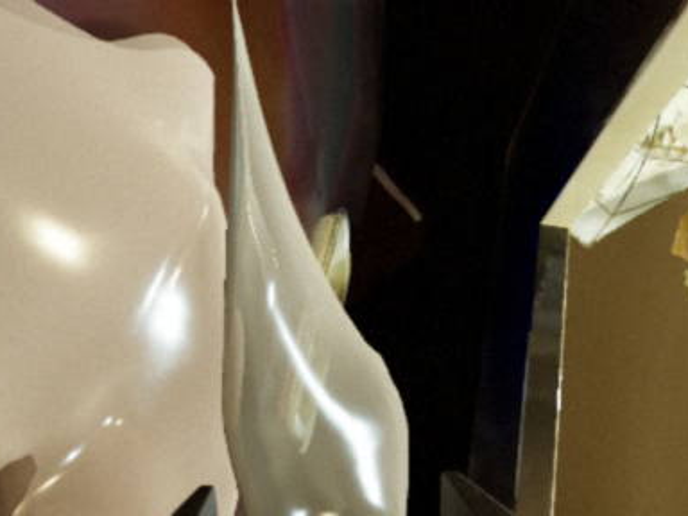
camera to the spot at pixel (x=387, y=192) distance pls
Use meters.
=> About 0.862 m from the camera.
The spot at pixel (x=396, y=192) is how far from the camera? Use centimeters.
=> Depth: 86.1 cm.
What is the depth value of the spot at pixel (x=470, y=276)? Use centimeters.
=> That's 79.7 cm.
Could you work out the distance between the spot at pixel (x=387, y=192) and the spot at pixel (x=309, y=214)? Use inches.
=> Looks like 17.4 in.
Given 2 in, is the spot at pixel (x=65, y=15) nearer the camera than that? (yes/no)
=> No.
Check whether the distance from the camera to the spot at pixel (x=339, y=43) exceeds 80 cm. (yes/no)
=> No.
